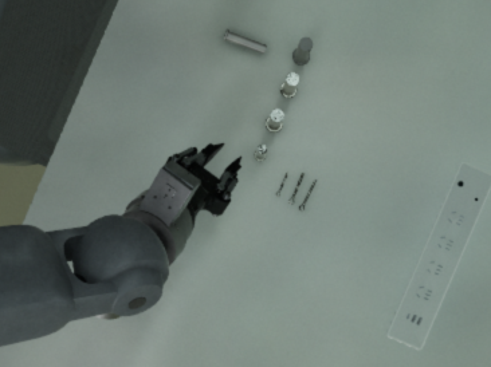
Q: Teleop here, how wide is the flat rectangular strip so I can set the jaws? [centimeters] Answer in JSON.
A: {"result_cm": 6.0}
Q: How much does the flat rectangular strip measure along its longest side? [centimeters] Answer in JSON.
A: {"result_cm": 29.1}
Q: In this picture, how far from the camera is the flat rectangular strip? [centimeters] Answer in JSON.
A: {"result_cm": 106.9}
